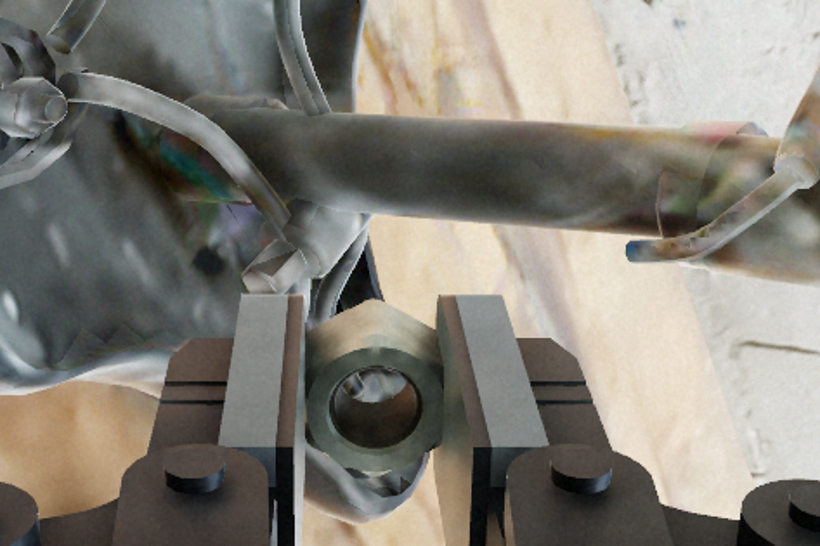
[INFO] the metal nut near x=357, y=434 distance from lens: 16 centimeters
